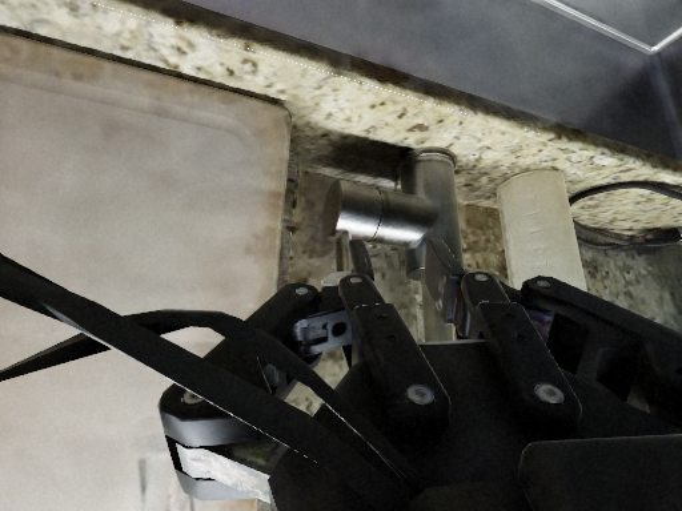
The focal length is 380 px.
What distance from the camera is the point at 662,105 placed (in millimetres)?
397

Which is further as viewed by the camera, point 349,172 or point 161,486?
point 349,172

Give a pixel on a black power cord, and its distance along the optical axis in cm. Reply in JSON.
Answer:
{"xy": [653, 240], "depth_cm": 48.5}

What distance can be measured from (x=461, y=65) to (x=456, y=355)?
0.272 m

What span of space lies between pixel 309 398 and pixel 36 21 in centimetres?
29.5

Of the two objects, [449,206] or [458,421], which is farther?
[449,206]

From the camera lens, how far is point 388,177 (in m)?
0.374

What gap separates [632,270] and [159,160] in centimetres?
56.3

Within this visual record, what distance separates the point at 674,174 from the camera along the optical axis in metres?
0.370

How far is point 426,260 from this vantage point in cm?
17.1

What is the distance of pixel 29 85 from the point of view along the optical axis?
0.213 m

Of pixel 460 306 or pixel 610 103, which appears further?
pixel 610 103

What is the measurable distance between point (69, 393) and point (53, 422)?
1.5 centimetres

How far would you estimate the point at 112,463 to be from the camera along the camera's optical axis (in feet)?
0.668

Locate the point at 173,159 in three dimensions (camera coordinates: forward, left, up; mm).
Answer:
(236, 103, 60)

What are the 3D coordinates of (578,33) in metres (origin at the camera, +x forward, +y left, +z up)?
(0.372, -0.231, 0.215)

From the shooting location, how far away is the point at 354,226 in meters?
0.288

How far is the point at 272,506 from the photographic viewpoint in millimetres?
75

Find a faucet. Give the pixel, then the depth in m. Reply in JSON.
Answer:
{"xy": [350, 212], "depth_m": 0.282}
